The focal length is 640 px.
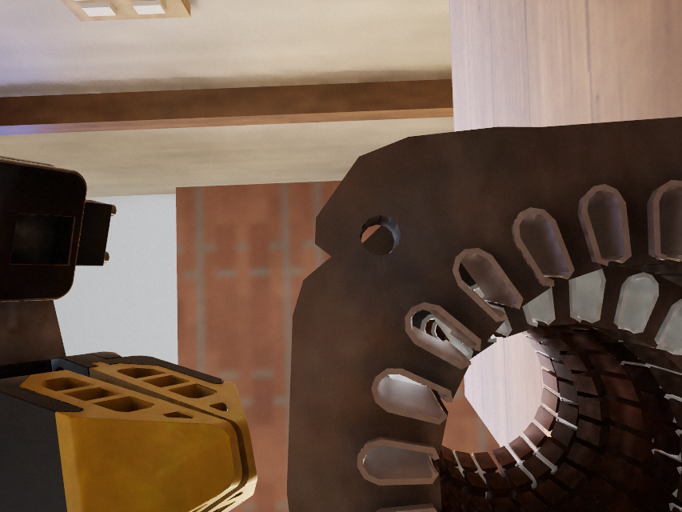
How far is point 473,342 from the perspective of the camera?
10.6cm

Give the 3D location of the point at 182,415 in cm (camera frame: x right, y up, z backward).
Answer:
(-3.9, -3.9, -16.0)

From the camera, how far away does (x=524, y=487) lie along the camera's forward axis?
270 millimetres

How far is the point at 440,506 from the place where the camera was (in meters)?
0.11

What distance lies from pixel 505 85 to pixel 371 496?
16.56 inches

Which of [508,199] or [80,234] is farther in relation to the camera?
[80,234]

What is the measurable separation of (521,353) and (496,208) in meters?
0.37

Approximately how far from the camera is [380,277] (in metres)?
0.11

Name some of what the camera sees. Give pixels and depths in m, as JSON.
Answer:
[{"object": "stator", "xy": [559, 188], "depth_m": 0.109}]

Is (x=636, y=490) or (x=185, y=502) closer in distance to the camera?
(x=185, y=502)

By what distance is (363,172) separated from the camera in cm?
11.1

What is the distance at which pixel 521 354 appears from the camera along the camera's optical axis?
461 mm

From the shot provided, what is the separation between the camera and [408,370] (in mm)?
110

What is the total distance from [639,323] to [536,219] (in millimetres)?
49

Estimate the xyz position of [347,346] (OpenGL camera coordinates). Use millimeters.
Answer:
(1, -16, -110)

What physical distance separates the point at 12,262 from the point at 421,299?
14.9 centimetres

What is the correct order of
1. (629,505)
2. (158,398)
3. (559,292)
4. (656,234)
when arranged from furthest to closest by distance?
1. (629,505)
2. (158,398)
3. (559,292)
4. (656,234)

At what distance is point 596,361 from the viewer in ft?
0.75
